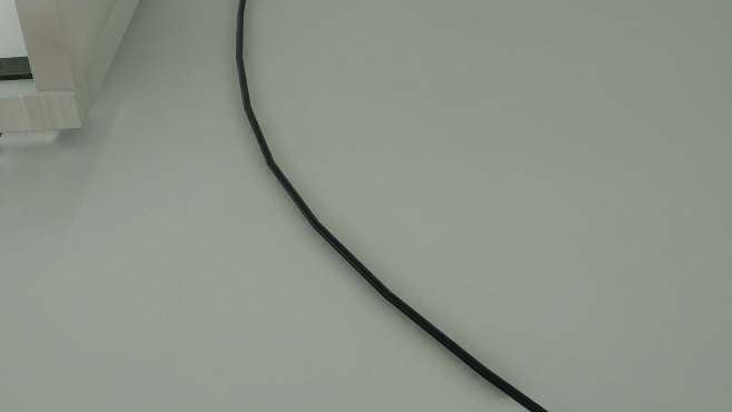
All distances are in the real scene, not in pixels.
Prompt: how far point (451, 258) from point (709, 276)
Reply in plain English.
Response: In the real scene, point (451, 258) and point (709, 276) are separated by 0.092 m, point to point.

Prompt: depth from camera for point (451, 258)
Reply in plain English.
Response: Looking through the camera, point (451, 258) is about 0.549 m away.

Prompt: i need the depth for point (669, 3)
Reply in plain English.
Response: Point (669, 3) sits 0.712 m from the camera.

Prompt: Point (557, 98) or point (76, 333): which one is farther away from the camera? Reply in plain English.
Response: For point (557, 98) versus point (76, 333), the deeper object is point (557, 98).

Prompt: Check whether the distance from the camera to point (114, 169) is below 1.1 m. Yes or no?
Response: yes

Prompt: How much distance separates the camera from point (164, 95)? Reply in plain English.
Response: From the lens, point (164, 95) is about 0.683 m away.

